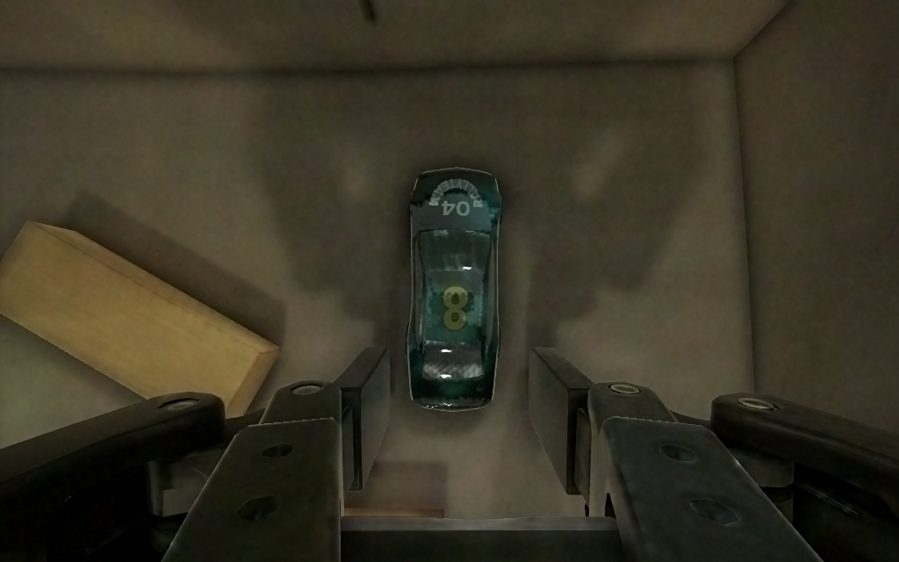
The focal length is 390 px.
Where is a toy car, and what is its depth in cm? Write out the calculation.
Location: (453, 308)
Endpoints: (452, 411), (454, 167)
Span in the image = √((454 - 452)² + (411 - 167)²) = 244 px
Actual span ≈ 6.9 cm
Depth = focal length × actual span / span in the image = 390 × 6.9 / 244 = 11.0 cm
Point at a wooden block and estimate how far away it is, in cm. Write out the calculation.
Location: (74, 284)
Endpoints: (5, 254), (254, 396)
Span in the image = √((254 - 5)² + (396 - 254)²) = 287 px
Actual span ≈ 7.9 cm
Depth = focal length × actual span / span in the image = 390 × 7.9 / 287 = 10.7 cm
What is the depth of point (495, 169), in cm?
12.6
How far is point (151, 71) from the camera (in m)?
0.128
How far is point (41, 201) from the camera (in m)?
0.125
